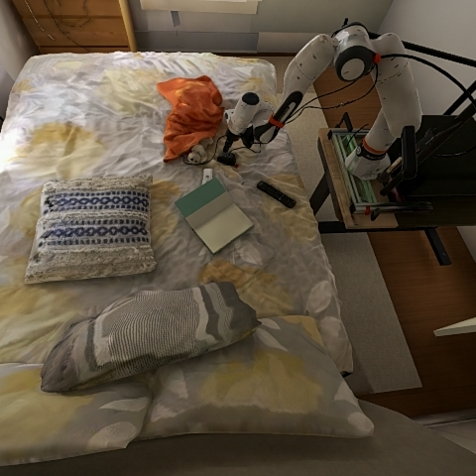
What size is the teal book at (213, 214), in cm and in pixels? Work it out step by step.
True size ~ 30.0 cm
Edge pixels: (195, 189), (233, 240)
Apparent size = sqrt((233 - 195)**2 + (240 - 189)**2) = 64 px
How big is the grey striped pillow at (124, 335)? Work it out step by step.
True size ~ 63.1 cm
Edge pixels: (46, 359), (242, 300)
Apparent size = sqrt((242 - 46)**2 + (359 - 300)**2) = 205 px
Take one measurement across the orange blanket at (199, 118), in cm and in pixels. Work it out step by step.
True size ~ 31.3 cm
Edge pixels: (165, 121), (222, 116)
Apparent size = sqrt((222 - 165)**2 + (121 - 116)**2) = 57 px
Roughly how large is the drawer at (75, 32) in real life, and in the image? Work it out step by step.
True size ~ 79.9 cm
Edge pixels: (29, 32), (126, 32)
Apparent size = 126 - 29 = 97 px
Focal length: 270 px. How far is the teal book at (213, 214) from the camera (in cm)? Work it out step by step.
Distance = focal length * true size / apparent size = 270 * 30.0 / 64 = 126.6 cm
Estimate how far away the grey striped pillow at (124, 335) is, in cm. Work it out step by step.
Distance = focal length * true size / apparent size = 270 * 63.1 / 205 = 83.1 cm
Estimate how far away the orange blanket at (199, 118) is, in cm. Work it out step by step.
Distance = focal length * true size / apparent size = 270 * 31.3 / 57 = 148.3 cm
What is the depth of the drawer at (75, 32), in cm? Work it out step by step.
Distance = focal length * true size / apparent size = 270 * 79.9 / 97 = 222.4 cm
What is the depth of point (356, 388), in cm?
160.8
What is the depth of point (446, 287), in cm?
193.0
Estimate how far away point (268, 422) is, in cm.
71.1
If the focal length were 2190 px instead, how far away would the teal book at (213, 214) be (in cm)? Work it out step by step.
Distance = focal length * true size / apparent size = 2190 * 30.0 / 64 = 1026.6 cm
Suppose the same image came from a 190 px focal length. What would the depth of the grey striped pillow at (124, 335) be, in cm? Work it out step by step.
Distance = focal length * true size / apparent size = 190 * 63.1 / 205 = 58.5 cm
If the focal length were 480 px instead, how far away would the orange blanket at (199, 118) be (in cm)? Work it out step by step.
Distance = focal length * true size / apparent size = 480 * 31.3 / 57 = 263.6 cm
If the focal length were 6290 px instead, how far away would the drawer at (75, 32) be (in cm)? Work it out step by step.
Distance = focal length * true size / apparent size = 6290 * 79.9 / 97 = 5181.1 cm
